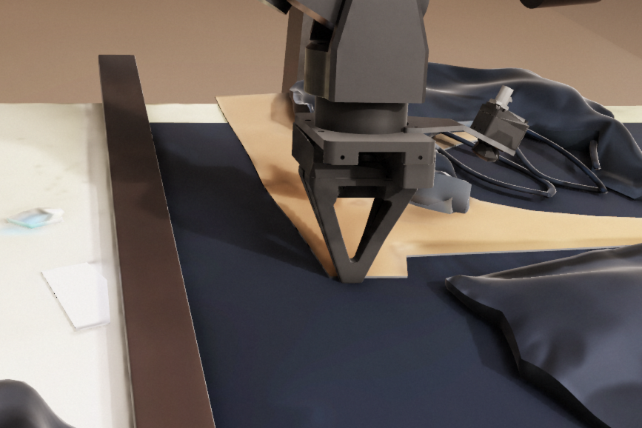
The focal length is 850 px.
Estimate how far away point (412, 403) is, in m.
0.442
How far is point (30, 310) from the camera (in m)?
0.487
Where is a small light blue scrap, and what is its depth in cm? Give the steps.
Position in the image: (43, 216)
Edge pixels: (12, 223), (63, 211)
Apparent size = sqrt((63 - 12)^2 + (223 - 211)^2) = 52 px
Real size: about 3.4 cm
Distance = focal length * real size / apparent size = 850 * 3.4 / 52 = 55.6 cm
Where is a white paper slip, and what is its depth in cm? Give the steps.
Position in the image: (84, 306)
Edge pixels: (58, 301), (108, 291)
Apparent size = sqrt((108 - 58)^2 + (301 - 291)^2) = 51 px
Real size: about 2.9 cm
Distance = focal length * real size / apparent size = 850 * 2.9 / 51 = 48.3 cm
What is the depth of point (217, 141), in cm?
71.9
